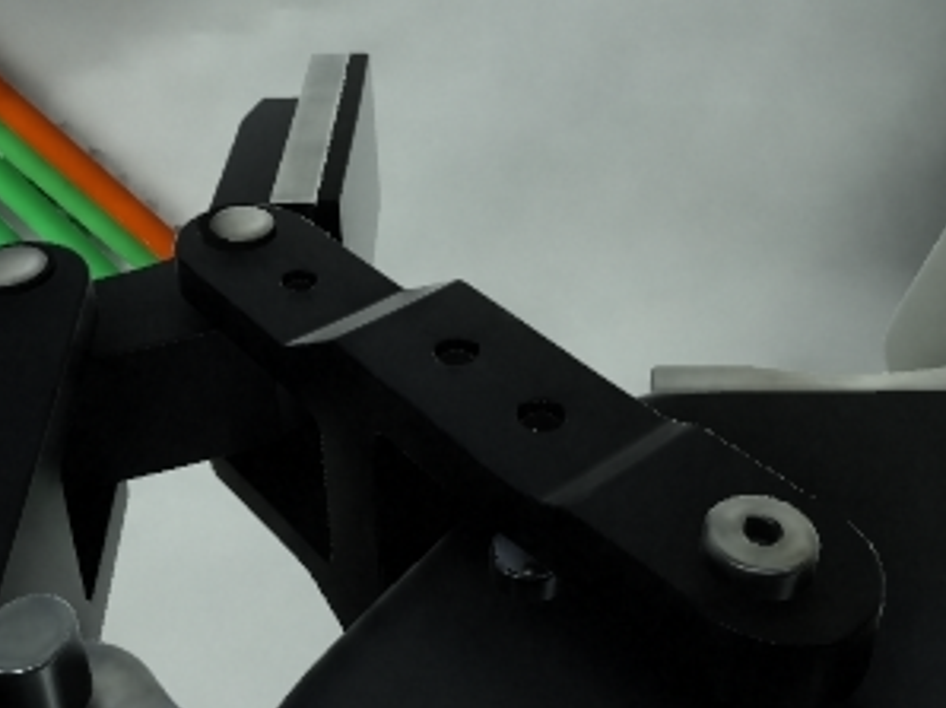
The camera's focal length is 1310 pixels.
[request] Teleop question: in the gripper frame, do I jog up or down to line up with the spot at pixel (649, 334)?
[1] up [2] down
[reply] 2
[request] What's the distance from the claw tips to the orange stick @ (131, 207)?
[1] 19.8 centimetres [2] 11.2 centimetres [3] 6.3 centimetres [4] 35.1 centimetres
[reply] 1
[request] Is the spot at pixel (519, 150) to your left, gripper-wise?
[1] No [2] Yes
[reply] 2
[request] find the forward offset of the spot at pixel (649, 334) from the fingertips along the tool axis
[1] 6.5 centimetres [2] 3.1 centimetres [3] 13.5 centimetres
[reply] 3
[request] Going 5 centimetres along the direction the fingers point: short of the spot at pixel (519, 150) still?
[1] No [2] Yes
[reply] 2
